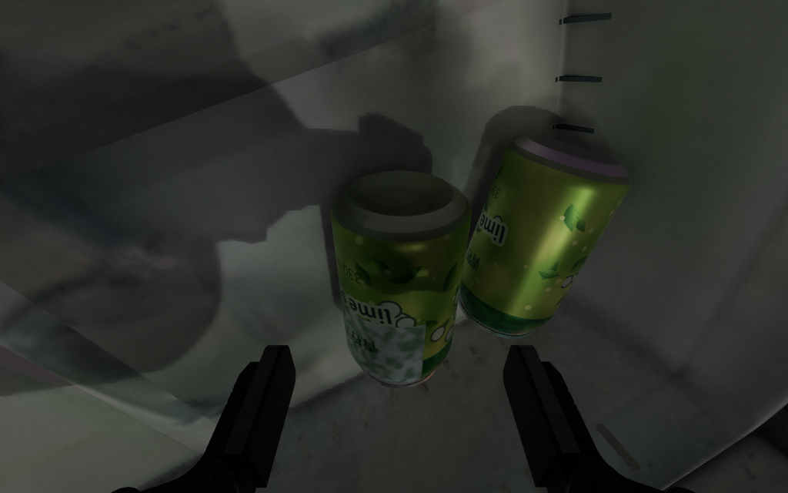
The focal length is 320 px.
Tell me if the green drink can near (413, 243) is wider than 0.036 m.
yes
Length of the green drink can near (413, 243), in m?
I'd put the green drink can near (413, 243) at 0.116 m.
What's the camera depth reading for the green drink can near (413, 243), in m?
About 0.127 m from the camera.
